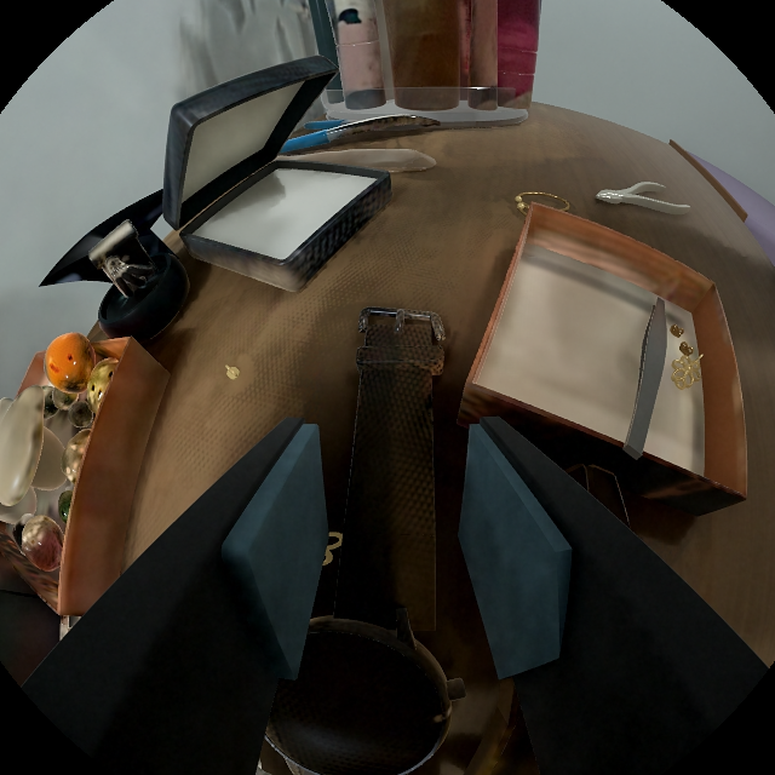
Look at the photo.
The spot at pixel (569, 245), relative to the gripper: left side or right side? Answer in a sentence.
I'd say right.

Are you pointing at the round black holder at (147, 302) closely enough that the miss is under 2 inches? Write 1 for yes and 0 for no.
0

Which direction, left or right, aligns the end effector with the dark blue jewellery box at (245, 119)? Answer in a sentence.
That's left.

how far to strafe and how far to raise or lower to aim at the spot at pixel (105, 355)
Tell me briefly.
Roughly 4.4 inches left and 1.0 inches up.

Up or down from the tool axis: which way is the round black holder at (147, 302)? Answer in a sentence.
In the gripper's frame, the vertical direction toward the round black holder at (147, 302) is up.

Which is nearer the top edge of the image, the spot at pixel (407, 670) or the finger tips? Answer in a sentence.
The finger tips are closer to the top edge than the spot at pixel (407, 670).

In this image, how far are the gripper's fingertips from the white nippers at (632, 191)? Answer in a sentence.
That's about 8.9 inches.

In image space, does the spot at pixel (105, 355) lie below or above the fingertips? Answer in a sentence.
In the 2D image, the spot at pixel (105, 355) is above the fingertips.

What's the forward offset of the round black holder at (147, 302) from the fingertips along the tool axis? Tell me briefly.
1.9 inches or so.

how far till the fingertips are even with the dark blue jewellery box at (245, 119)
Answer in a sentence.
The dark blue jewellery box at (245, 119) is 2.6 inches ahead.

